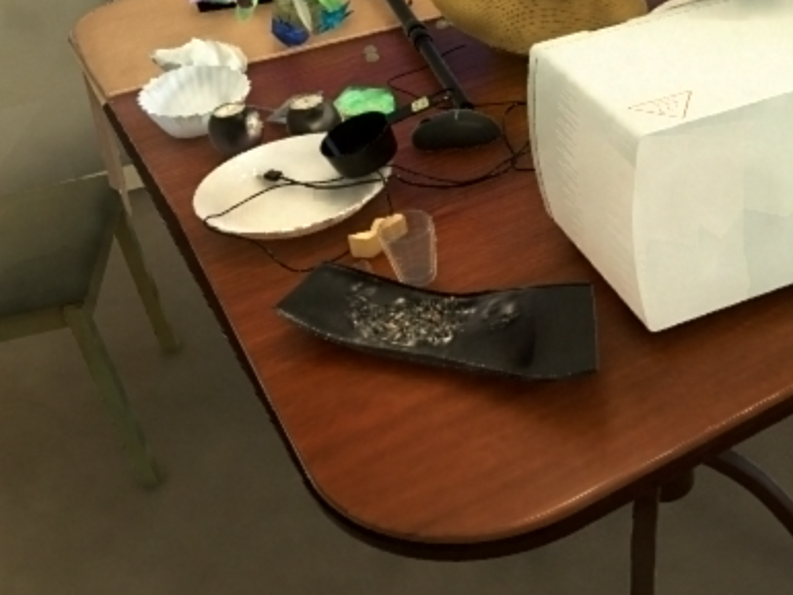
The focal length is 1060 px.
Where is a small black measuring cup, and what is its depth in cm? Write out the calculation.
Position in the image: (365, 130)
Edge pixels: (331, 165), (449, 86)
Size in the image = √((449 − 331)² + (165 − 86)²) = 142 px
Actual size ≈ 15.6 cm
Distance from the camera = focal length × actual size / size in the image = 1060 × 15.6 / 142 = 116.5 cm
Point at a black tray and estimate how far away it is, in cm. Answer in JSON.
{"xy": [437, 330], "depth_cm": 93.5}
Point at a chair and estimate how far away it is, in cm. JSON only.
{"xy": [46, 252], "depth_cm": 185.2}
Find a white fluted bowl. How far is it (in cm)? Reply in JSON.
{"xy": [188, 95], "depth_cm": 145.3}
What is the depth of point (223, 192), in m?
1.202
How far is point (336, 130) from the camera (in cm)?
121.4
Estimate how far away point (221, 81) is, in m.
1.450
